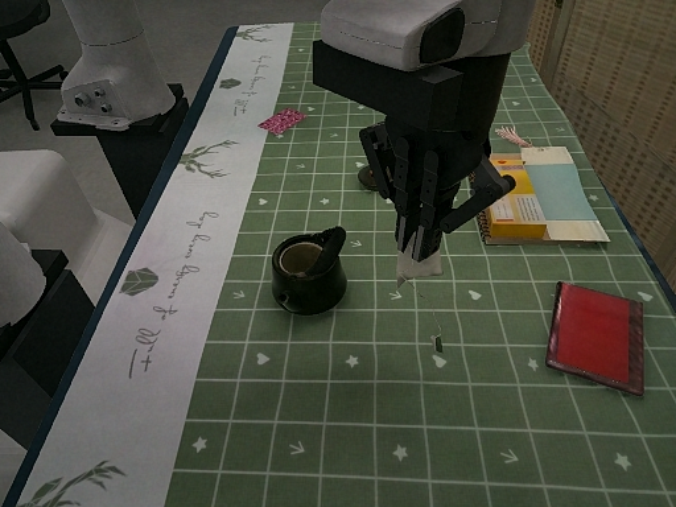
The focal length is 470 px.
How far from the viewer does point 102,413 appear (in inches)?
19.43

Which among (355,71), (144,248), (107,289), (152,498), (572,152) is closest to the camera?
(355,71)

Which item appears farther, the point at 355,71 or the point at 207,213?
the point at 207,213

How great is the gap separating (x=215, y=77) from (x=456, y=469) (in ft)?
3.09

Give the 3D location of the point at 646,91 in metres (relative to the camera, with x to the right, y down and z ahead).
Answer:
(0.566, -0.297, 0.872)

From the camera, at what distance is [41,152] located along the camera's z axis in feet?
2.67

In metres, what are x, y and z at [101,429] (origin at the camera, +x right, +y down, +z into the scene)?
(-0.240, 0.179, 0.481)

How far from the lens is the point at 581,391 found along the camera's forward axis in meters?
0.48

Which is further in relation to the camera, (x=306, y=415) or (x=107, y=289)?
(x=107, y=289)

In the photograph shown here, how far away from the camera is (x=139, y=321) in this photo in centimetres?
57.8

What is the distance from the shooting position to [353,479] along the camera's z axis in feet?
1.42

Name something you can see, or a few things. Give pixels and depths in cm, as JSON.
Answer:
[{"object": "teabag", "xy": [424, 268], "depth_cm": 40.9}, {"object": "black kettle", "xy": [314, 293], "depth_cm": 54.2}, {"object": "brown spiral notebook", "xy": [501, 242], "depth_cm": 63.3}]

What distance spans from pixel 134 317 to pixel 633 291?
0.60 m

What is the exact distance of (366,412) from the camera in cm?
47.9

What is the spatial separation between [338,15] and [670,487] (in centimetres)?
46.8

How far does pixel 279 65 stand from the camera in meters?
1.09

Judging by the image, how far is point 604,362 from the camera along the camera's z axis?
0.49 metres

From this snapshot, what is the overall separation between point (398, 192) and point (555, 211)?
381 millimetres
